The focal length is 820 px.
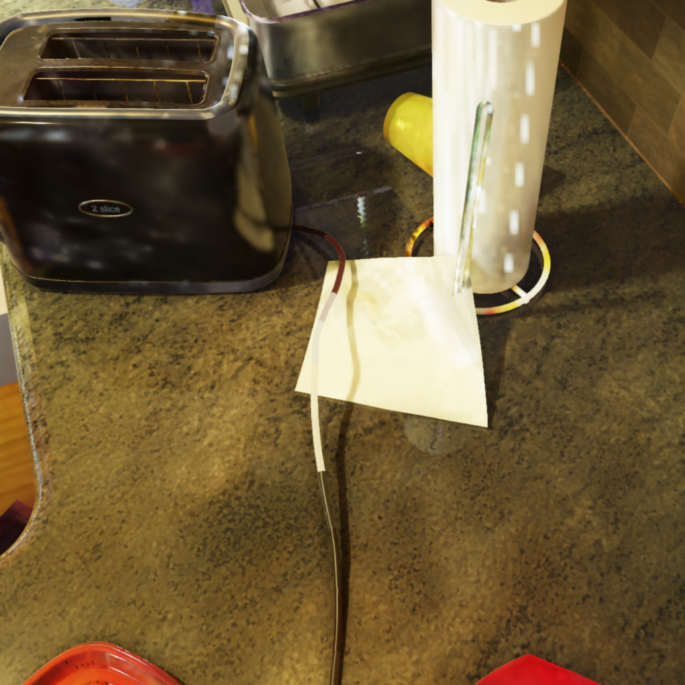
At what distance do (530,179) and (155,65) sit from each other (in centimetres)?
30.1

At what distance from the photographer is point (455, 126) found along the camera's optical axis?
1.888 feet

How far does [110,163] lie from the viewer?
61.6 cm

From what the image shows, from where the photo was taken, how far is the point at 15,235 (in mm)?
686

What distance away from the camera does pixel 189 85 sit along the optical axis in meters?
0.648

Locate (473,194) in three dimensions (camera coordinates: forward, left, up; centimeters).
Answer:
(62.0, -9.9, 11.2)

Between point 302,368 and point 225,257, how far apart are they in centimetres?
11.5

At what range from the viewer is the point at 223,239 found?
67.7 centimetres

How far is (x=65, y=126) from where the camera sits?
0.598 m

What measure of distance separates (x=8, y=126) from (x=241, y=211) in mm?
182

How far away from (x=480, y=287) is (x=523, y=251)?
0.049m

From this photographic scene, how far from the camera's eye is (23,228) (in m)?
0.676

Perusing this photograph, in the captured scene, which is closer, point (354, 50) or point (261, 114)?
point (261, 114)

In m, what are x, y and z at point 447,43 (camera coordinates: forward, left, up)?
(0.525, -0.067, 0.191)

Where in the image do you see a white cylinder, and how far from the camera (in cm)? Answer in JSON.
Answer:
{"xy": [485, 103], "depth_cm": 51.6}

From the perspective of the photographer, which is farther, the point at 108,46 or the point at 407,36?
the point at 407,36

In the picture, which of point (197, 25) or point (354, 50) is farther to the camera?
point (354, 50)

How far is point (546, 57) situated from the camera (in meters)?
0.526
